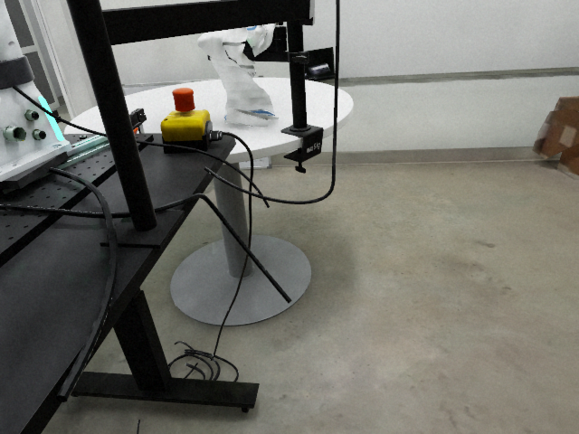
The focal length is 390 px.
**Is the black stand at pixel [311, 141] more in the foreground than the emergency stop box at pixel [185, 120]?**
No.

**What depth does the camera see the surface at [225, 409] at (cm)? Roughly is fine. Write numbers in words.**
One hundred thirteen centimetres.

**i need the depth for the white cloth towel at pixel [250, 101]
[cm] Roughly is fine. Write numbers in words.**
One hundred ten centimetres.

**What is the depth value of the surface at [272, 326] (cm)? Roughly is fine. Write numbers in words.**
One hundred thirty-nine centimetres.

